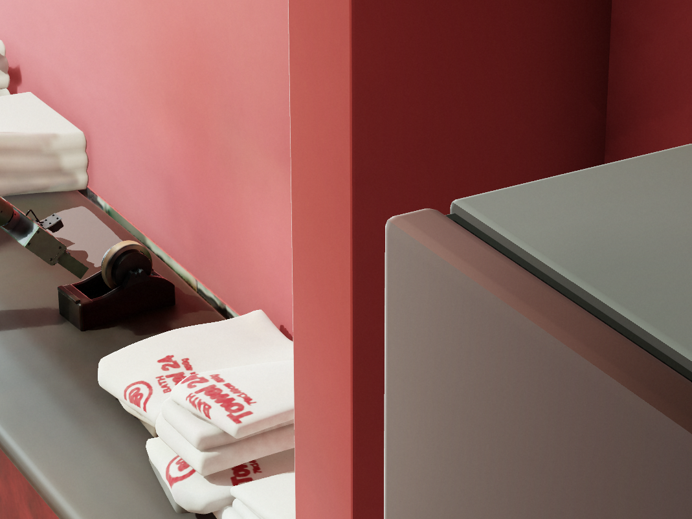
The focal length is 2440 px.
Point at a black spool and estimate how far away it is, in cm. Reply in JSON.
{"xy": [135, 261], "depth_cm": 430.4}
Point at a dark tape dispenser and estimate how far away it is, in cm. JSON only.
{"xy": [93, 311], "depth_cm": 427.4}
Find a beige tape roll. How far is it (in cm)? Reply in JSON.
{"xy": [110, 255], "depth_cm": 429.6}
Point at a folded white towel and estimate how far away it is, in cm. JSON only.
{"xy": [264, 402], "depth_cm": 368.7}
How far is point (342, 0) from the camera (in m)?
2.910
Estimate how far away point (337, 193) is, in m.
3.033
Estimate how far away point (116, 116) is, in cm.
466.0
